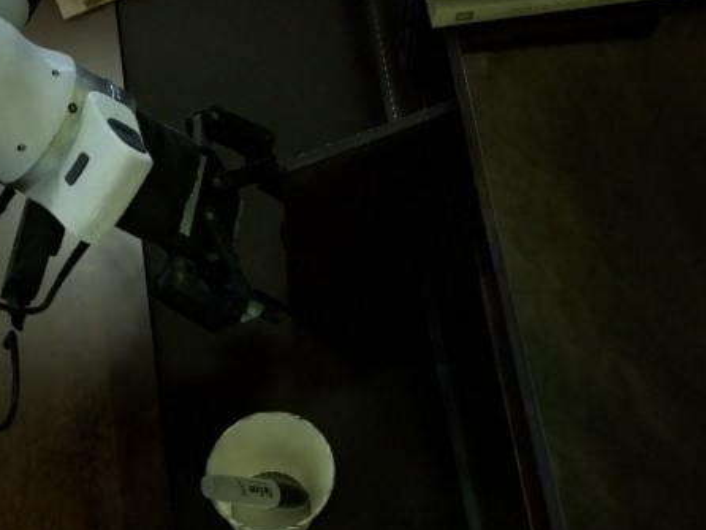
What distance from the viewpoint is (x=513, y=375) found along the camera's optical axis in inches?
38.87

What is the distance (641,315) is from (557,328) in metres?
0.054

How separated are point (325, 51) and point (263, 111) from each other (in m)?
0.082

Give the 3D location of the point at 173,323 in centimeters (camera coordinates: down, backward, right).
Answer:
(4.7, -114.2, -14.5)

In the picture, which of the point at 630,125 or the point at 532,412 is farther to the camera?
the point at 630,125

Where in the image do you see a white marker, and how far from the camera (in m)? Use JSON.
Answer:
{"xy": [220, 484], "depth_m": 0.957}

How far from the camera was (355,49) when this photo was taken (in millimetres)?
1262

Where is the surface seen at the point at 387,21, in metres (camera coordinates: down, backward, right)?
(-0.217, -1.269, 0.030)

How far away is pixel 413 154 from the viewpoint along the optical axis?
1000 mm

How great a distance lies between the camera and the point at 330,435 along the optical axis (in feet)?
3.627

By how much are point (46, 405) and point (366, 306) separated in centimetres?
26.8

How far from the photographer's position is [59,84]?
852mm

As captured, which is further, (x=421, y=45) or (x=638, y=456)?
(x=421, y=45)

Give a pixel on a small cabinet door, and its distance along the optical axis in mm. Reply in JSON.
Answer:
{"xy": [347, 182], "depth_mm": 994}

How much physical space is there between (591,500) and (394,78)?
1.721 ft

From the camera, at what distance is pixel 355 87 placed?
4.083 ft

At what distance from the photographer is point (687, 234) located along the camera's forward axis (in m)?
0.905

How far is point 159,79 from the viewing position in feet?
4.073

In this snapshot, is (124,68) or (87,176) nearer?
(87,176)
